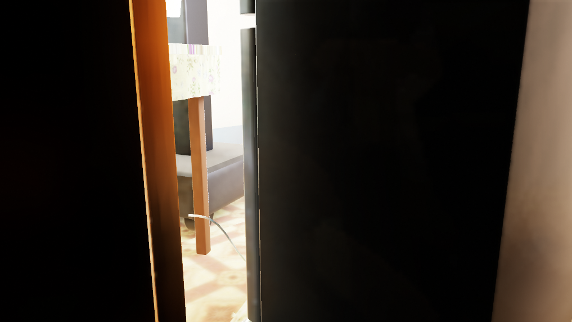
[request] Depth to the spot at (31, 222), please.
[a] 25.3 inches [b] 49.1 inches [c] 13.0 inches
[reply] [a] 25.3 inches
[request] How far away does the spot at (127, 228) sit from the point where this was shot?
[a] 56.0 inches [b] 29.5 inches
[reply] [b] 29.5 inches
[request] Estimate the distance from the camera to the spot at (170, 42).
[a] 7.3 inches [b] 32.5 inches [c] 68.3 inches [d] 15.5 inches
[reply] [c] 68.3 inches
